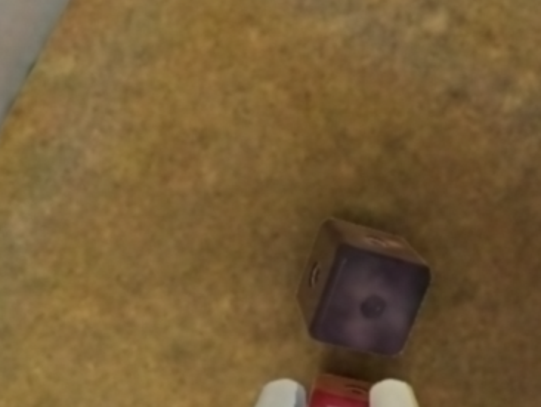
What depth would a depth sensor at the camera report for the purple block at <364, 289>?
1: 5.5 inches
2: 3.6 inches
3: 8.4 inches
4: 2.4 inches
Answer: 3: 8.4 inches
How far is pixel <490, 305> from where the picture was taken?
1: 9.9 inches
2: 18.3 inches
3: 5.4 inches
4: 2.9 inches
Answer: 1: 9.9 inches
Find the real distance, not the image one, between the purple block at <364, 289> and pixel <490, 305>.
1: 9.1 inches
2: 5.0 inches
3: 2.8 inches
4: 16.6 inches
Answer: 3: 2.8 inches
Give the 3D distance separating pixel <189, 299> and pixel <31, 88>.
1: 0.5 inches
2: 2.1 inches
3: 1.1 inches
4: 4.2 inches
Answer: 4: 4.2 inches
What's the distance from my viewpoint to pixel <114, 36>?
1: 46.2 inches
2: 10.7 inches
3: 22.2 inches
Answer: 2: 10.7 inches
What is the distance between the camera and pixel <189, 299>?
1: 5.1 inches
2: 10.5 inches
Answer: 2: 10.5 inches
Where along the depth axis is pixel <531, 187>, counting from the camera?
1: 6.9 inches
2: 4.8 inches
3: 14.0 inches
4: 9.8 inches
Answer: 4: 9.8 inches
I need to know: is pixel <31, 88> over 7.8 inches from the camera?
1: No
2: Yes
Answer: 2: Yes
